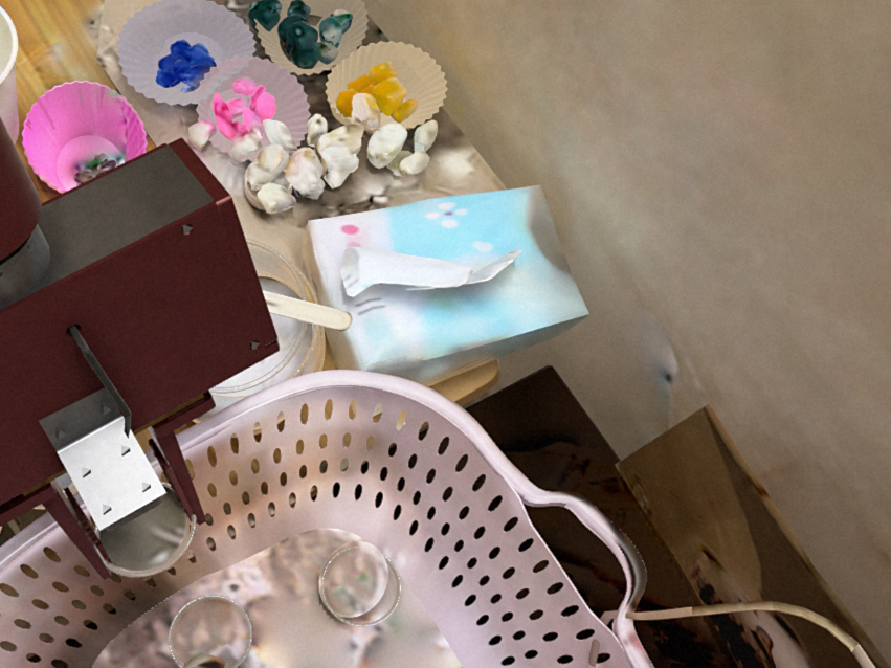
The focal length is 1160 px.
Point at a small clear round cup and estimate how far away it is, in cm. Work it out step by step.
Location: (228, 630)
Opposite edges: (168, 631), (252, 631)
Apparent size = 252 - 168 = 84 px
Actual size ≈ 4.5 cm
Distance = focal length * actual size / apparent size = 1160 * 4.5 / 84 = 62.1 cm
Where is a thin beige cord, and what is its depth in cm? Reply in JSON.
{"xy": [719, 607], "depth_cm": 51.8}
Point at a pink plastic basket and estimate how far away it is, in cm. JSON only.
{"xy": [435, 624], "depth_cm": 65.7}
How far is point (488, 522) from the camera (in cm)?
60.6
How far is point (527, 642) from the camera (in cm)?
62.1
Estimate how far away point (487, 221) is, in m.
0.68
